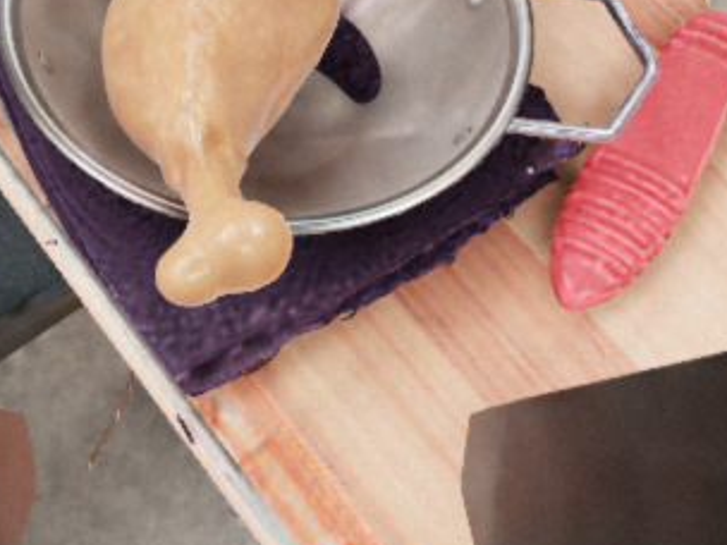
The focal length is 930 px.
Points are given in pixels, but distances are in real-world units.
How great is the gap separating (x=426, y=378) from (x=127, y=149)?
0.078 metres

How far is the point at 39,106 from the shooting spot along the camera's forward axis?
0.157 m

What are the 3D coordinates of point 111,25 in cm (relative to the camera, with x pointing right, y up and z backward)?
(-4.6, 4.5, -16.6)

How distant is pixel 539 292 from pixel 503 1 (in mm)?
62

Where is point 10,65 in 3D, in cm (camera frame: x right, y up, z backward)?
(-6.3, 3.7, -15.9)

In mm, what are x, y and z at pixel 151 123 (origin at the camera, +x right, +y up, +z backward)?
(-35, 24, -149)

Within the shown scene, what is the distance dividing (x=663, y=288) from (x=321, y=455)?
84 mm

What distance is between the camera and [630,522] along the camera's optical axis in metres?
0.064

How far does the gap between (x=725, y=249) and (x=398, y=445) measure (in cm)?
8.7

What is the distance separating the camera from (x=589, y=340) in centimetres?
20.2

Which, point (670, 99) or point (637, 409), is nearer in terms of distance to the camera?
point (637, 409)

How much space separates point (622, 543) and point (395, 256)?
5.07 inches

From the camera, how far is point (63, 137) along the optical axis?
155 mm

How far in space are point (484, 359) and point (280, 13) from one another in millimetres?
83

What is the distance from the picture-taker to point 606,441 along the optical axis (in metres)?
0.067

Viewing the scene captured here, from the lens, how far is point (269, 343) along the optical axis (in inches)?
7.21

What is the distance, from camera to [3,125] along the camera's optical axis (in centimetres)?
20.6

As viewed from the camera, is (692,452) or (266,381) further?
(266,381)

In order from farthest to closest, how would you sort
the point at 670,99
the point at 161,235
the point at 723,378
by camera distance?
1. the point at 670,99
2. the point at 161,235
3. the point at 723,378

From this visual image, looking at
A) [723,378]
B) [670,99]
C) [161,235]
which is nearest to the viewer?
[723,378]

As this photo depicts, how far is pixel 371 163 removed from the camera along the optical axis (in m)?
0.194

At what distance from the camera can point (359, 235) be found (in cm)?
19.3
